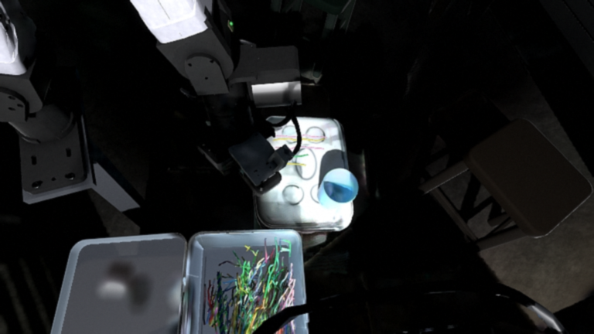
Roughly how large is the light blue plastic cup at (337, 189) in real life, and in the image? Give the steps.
Physical size ≈ 7.2 cm
Endpoints: (321, 181), (354, 197)
Size in the image = √((354 - 321)² + (197 - 181)²) = 37 px
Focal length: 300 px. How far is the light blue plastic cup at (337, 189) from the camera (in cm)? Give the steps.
Depth = focal length · physical size / size in the image = 300 · 7.2 / 37 = 58.4 cm
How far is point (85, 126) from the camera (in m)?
0.448
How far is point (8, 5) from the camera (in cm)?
26.8
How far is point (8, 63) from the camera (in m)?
0.288
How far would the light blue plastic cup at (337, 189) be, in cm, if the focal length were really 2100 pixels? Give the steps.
Depth = focal length · physical size / size in the image = 2100 · 7.2 / 37 = 408.6 cm
